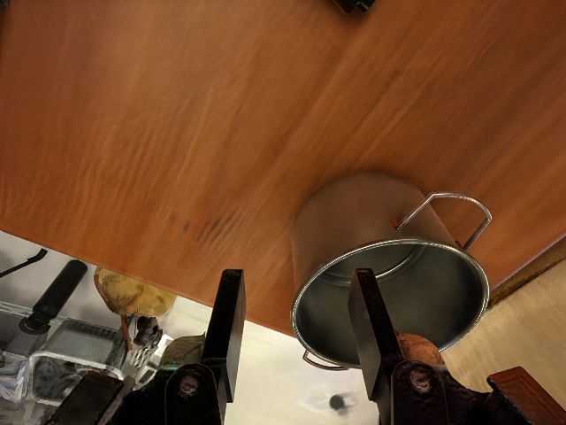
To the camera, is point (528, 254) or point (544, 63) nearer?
point (544, 63)

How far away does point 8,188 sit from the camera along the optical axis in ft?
0.66

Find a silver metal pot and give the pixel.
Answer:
(388, 208)

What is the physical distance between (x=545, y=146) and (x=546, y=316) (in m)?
0.12

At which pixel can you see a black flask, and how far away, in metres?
[46, 312], 1.099 metres

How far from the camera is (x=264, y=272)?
24.1cm

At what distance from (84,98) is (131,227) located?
0.270 feet

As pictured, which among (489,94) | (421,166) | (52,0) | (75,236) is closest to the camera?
(52,0)

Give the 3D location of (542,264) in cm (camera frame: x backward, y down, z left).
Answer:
(-24.4, 3.8, -19.0)

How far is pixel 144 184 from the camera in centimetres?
20.0

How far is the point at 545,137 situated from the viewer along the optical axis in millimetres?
185

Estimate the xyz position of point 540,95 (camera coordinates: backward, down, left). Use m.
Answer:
(-0.172, -0.061, -0.134)

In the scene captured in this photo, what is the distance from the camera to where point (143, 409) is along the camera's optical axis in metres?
0.08

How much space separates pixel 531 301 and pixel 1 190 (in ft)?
1.18

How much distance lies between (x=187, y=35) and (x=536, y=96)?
7.02 inches

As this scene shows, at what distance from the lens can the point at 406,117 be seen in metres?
0.18

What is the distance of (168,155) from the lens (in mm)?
190

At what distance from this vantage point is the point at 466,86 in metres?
0.17
